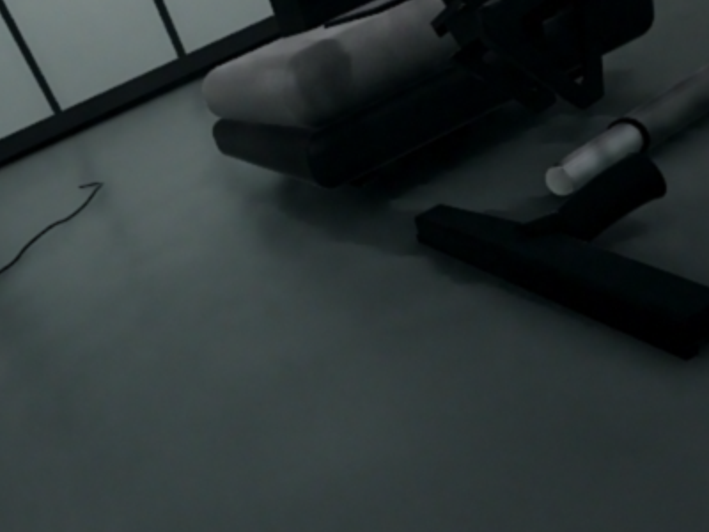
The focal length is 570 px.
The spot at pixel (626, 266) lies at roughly 39.5 cm from the camera.
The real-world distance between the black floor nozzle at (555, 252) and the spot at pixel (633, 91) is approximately 45.1 cm.
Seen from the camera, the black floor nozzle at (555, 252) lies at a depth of 43.0 cm.
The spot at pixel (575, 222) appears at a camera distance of 45.9 cm.
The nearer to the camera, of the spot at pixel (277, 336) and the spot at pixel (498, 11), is the spot at pixel (498, 11).
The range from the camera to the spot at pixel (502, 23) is 34.9 cm.
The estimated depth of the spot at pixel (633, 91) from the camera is 78.0 cm.
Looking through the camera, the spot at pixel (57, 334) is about 66.8 cm away.
